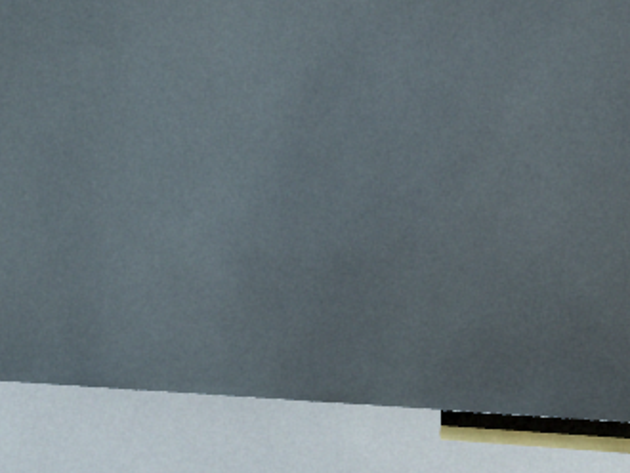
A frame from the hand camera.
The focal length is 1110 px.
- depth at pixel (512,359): 16 cm.
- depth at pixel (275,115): 16 cm.
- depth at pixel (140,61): 17 cm.
